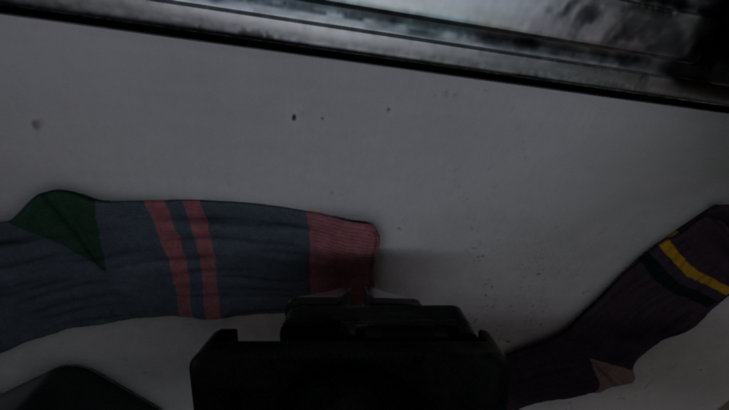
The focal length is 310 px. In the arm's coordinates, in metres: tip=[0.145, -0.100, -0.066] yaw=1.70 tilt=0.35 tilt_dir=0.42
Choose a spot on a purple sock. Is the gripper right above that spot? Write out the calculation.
Purple sock: at (642, 298)
Going straight down, the gripper lands at: (355, 278)
Gap right in the picture ~ 0.248 m
Gap up in the picture ~ -0.050 m
Picture right, in the arm's axes = (cos(yaw), sin(yaw)) = (cos(1.70), sin(1.70)) = (-0.129, 0.992)
Picture up, in the arm's axes = (-sin(yaw), cos(yaw)) = (-0.992, -0.129)
Move = gap right * picture right + gap up * picture up = 0.248 * (-0.129, 0.992) + (-0.050) * (-0.992, -0.129) = (0.018, 0.252) m
Target = tip + move = (0.145, -0.100) + (0.018, 0.252) = (0.163, 0.152) m
Length of the move = sqrt(0.018**2 + 0.252**2) = 0.253 m
Lined up (within 0.02 m)? 0.253 >= 0.02, so no
